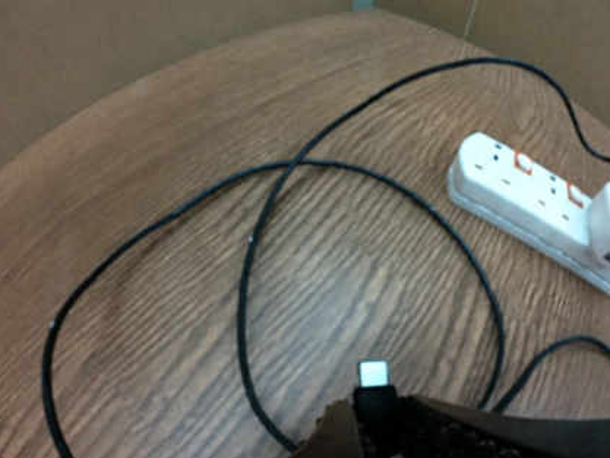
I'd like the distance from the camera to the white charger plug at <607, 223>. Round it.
12 cm
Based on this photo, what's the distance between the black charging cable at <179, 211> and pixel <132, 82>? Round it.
24 cm
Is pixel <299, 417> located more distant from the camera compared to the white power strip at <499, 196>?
no
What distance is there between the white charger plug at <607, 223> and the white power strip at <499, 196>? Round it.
8 cm
